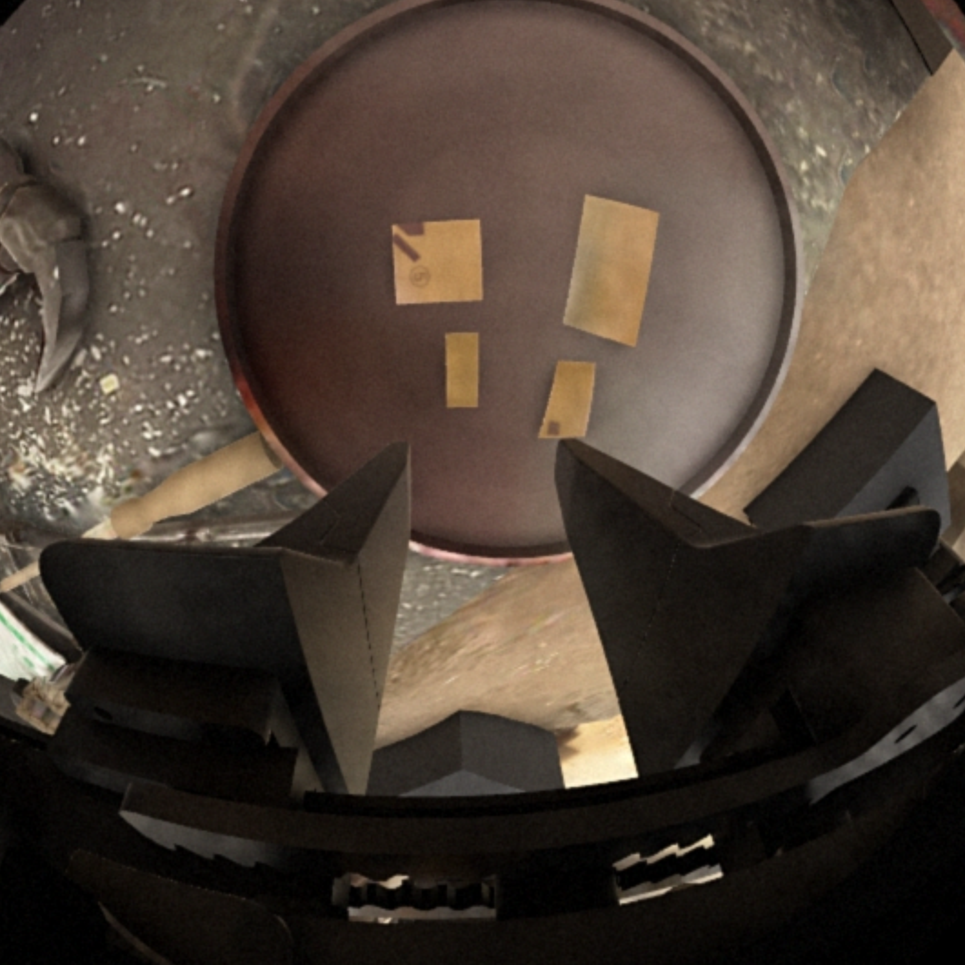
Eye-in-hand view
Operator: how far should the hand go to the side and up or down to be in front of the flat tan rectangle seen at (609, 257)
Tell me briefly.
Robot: Move the gripper 4.8 centimetres right and 4.2 centimetres up.
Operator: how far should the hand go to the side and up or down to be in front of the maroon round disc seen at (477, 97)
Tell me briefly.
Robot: Move the gripper 0.2 centimetres right and 9.2 centimetres up.
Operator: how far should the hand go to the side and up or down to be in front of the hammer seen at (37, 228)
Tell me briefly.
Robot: Move the gripper 15.1 centimetres left and 6.4 centimetres up.
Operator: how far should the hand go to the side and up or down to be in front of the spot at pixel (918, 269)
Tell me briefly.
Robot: Move the gripper 31.2 centimetres right and 7.0 centimetres up.
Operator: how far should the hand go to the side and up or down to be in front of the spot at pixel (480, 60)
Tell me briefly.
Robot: Move the gripper 0.2 centimetres right and 10.3 centimetres up.
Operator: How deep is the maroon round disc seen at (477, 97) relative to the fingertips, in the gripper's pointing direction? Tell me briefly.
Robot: 6.2 centimetres more.
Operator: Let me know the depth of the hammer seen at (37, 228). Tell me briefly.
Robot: Depth: 13.1 centimetres.
